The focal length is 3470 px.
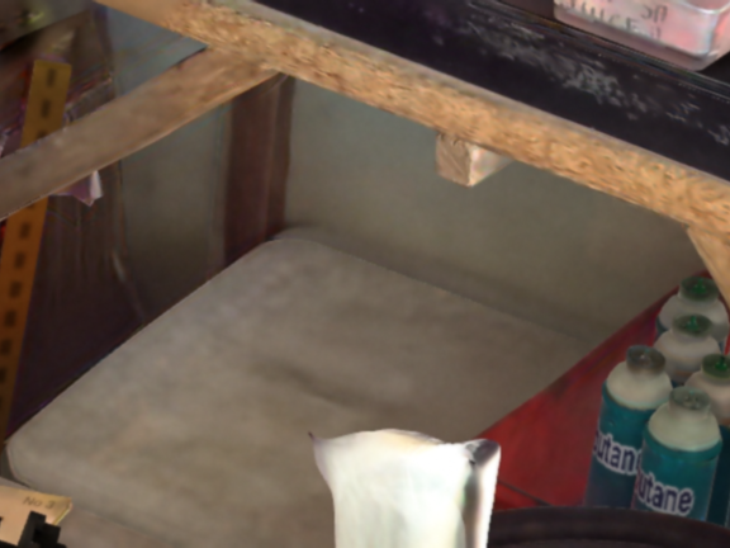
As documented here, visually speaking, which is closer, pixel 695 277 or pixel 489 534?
pixel 489 534

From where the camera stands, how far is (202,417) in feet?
10.426

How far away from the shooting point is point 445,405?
10.620ft

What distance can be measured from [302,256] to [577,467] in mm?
496

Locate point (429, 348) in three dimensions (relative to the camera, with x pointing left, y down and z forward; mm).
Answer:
(-61, 71, 3323)

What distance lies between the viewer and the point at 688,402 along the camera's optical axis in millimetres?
2901

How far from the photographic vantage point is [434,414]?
3222mm

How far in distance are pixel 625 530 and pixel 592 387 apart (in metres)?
0.316

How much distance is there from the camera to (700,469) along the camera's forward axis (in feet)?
9.528

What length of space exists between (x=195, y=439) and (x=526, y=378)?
34.3 centimetres

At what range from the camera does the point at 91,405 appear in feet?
10.392

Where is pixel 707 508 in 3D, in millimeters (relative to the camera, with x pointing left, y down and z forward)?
(-290, 198, 2943)

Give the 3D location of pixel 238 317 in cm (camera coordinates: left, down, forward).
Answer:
(12.1, 4.2, 333.6)

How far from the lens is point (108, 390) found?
319.3 centimetres

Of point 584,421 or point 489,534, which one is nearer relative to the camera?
point 489,534

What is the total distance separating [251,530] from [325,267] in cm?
47.5

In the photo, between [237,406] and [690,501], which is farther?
[237,406]

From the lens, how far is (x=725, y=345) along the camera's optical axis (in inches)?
121.62

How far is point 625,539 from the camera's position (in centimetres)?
272.9

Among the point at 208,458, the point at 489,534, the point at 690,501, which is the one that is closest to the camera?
the point at 489,534

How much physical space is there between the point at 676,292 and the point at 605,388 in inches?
7.69

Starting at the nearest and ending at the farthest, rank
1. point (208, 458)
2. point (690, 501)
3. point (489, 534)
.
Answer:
1. point (489, 534)
2. point (690, 501)
3. point (208, 458)

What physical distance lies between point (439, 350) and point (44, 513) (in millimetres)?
492
